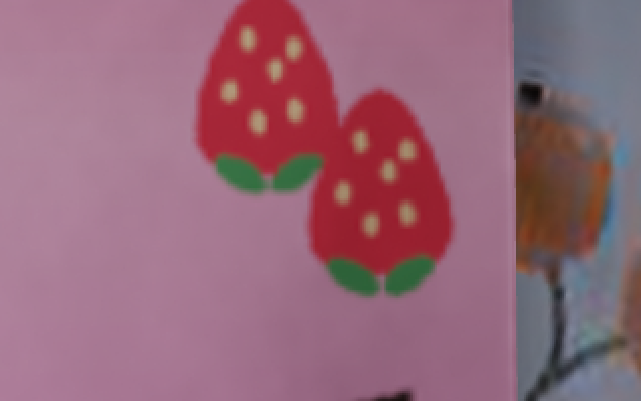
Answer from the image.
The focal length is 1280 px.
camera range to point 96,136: 11.5 cm
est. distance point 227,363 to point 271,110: 2.3 cm
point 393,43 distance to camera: 11.8 cm
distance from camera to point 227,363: 11.5 cm
